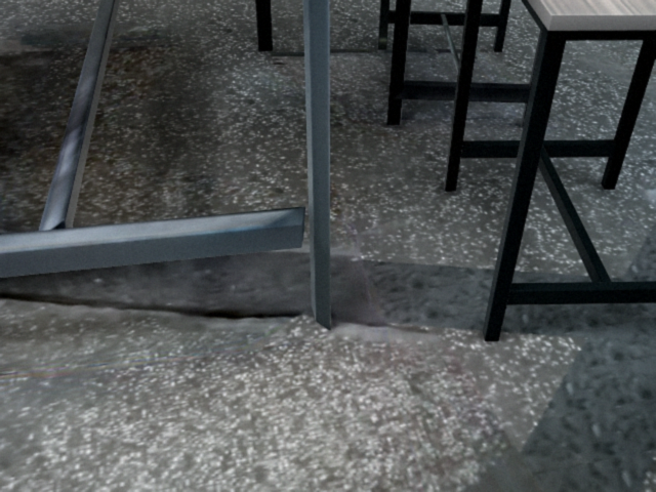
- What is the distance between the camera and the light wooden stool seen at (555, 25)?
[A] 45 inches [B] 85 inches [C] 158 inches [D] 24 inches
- [D] 24 inches
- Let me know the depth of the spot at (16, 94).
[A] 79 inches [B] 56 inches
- [B] 56 inches
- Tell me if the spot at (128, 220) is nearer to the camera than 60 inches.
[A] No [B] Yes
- [B] Yes
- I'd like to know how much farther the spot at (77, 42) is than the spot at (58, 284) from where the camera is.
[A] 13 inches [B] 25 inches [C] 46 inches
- [B] 25 inches
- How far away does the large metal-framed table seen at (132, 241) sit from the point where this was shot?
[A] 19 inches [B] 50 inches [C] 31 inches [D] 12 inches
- [C] 31 inches
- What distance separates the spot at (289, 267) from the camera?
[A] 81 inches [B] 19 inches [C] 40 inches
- [C] 40 inches
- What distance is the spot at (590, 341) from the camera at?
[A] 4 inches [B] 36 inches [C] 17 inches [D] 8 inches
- [B] 36 inches
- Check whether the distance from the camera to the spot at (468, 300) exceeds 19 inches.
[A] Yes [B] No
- [A] Yes
